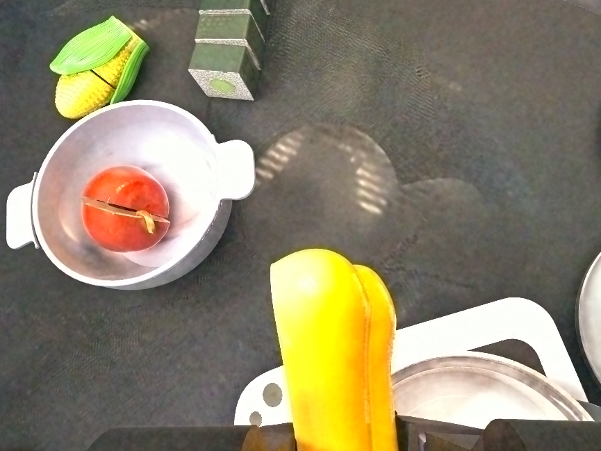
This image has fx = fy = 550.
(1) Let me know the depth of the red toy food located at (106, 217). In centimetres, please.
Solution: around 32.7 cm
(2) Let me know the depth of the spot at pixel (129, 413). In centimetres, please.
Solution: around 34.7 cm
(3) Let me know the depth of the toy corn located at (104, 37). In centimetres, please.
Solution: around 38.1 cm
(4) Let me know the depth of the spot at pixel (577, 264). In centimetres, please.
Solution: around 31.7 cm
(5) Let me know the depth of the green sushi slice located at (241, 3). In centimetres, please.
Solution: around 37.2 cm
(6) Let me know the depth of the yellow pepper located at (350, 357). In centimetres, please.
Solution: around 11.5 cm
